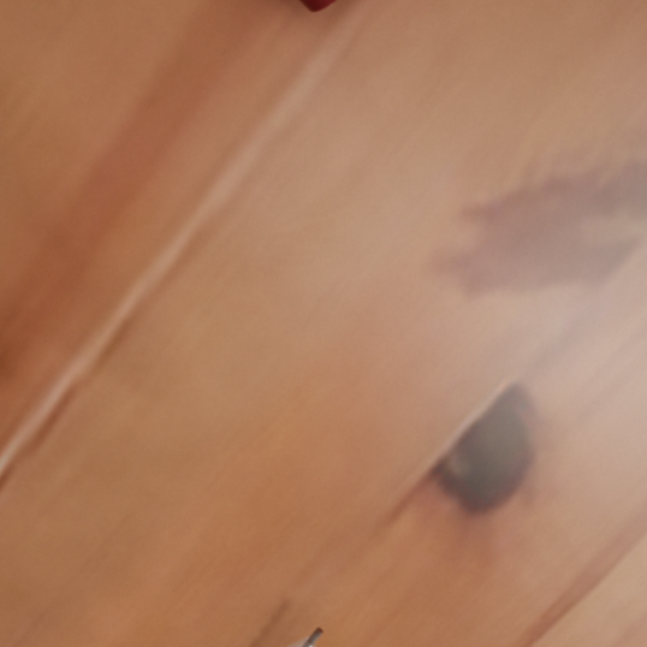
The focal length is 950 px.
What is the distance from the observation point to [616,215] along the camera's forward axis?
0.606 ft

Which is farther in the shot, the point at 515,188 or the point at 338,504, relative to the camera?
the point at 338,504

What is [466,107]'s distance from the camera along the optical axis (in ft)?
0.54

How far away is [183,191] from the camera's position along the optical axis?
0.520 feet

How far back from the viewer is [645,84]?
0.569 feet

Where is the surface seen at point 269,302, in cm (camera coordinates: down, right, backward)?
(-0.4, -1.0, -17.2)

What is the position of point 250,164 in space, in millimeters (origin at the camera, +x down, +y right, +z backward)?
(-27, -12, -160)

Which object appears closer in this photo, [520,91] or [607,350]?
[520,91]

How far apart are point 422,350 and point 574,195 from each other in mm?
40

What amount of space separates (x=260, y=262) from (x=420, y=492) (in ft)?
0.22

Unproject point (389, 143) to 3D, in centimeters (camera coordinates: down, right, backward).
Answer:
(-3.1, 1.1, -16.5)

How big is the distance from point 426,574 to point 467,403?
0.04 m

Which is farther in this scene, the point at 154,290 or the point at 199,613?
the point at 199,613

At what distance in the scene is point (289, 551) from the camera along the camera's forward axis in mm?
201

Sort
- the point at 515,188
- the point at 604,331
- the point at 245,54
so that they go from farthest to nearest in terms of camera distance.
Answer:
the point at 604,331 → the point at 515,188 → the point at 245,54

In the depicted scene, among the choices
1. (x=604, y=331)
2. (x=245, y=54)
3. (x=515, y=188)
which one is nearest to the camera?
(x=245, y=54)

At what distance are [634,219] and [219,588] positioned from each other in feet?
0.37

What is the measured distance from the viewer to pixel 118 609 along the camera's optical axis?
0.641ft

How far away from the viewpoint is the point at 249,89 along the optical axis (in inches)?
6.05

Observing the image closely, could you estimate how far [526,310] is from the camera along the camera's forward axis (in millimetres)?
189

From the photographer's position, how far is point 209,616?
203 millimetres

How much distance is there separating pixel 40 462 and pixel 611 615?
14.8 cm

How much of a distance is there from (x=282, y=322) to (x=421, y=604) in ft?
0.28
